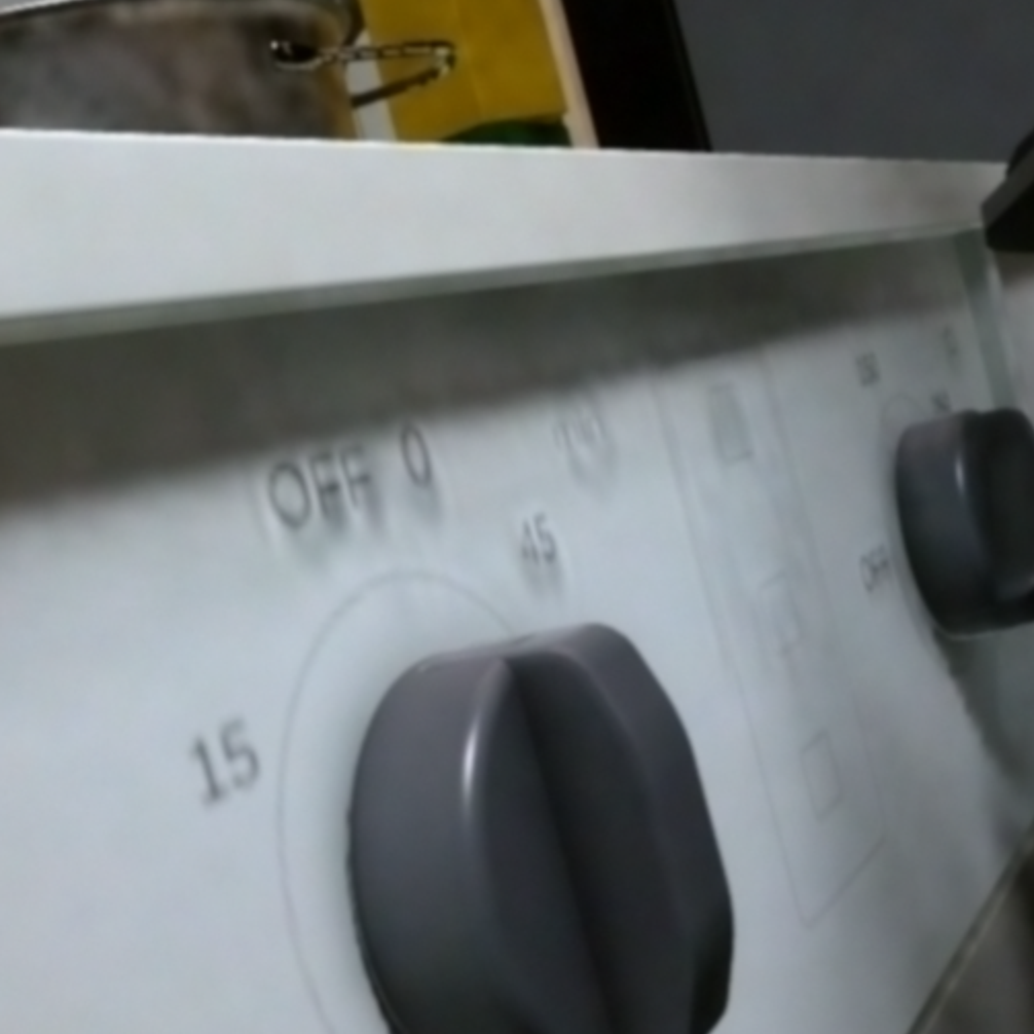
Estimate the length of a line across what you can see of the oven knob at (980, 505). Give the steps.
Physical size ≈ 3.9 cm
Endpoints: (962, 409), (1004, 631)
Size in the image = √((1004 - 962)² + (631 - 409)²) = 226 px
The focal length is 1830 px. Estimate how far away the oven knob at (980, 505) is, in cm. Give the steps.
Distance from the camera = focal length · physical size / size in the image = 1830 · 3.9 / 226 = 31.6 cm
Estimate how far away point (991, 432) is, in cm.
32.1
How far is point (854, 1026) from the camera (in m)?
0.245
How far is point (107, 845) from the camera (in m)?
0.126
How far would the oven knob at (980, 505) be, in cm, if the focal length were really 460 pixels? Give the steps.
Distance from the camera = focal length · physical size / size in the image = 460 · 3.9 / 226 = 7.9 cm
